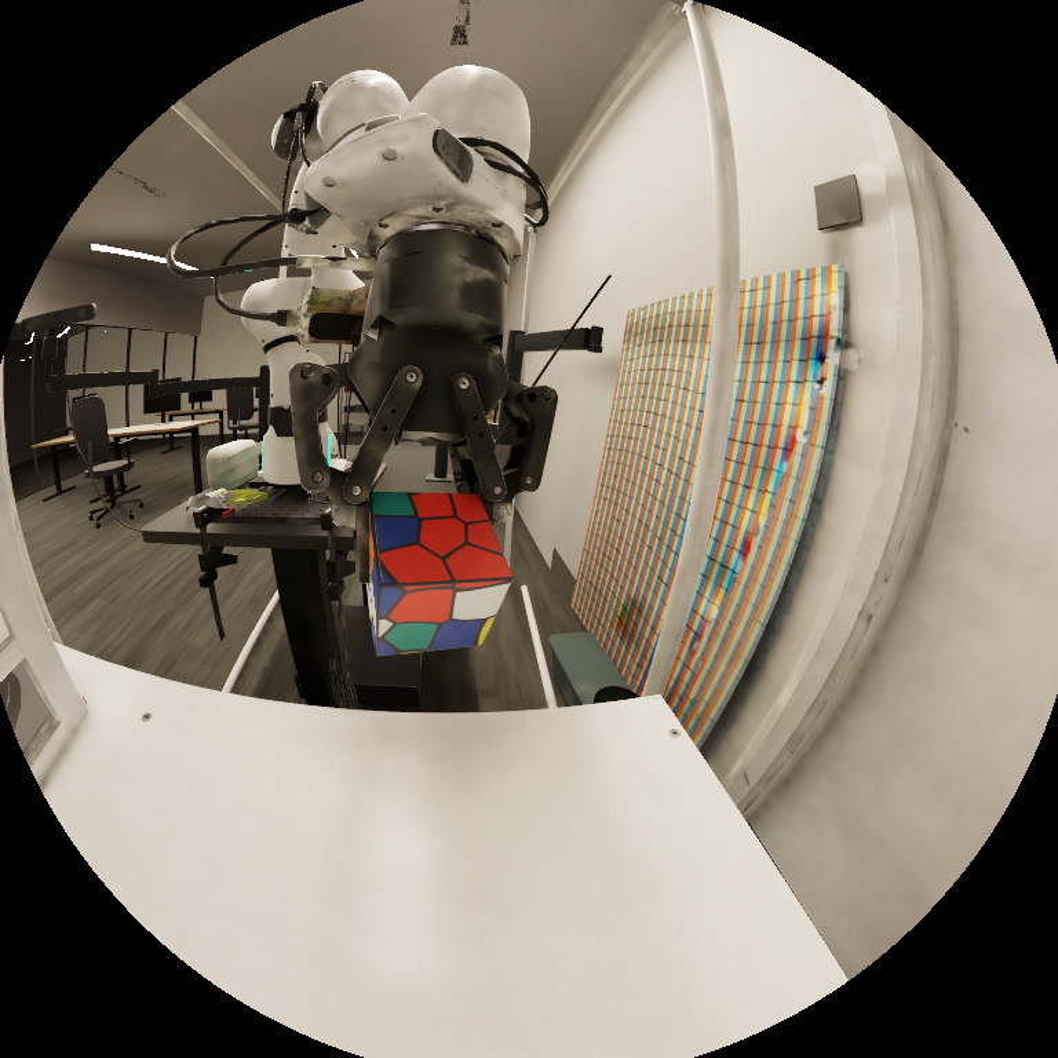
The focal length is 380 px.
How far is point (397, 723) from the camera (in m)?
0.172
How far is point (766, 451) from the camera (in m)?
0.678
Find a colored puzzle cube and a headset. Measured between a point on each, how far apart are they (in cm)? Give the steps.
Colored puzzle cube: at (459, 572), depth ≈ 15.3 cm
Headset: at (226, 459), depth ≈ 61.1 cm
Offset across the image ≈ 62.2 cm
Depth offset = 61.1 − 15.3 = 45.8 cm
Straight-line distance = √(offset across the image² + depth offset²) = √(62.2² + 45.8²) = 77.2 cm
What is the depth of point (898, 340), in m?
0.354
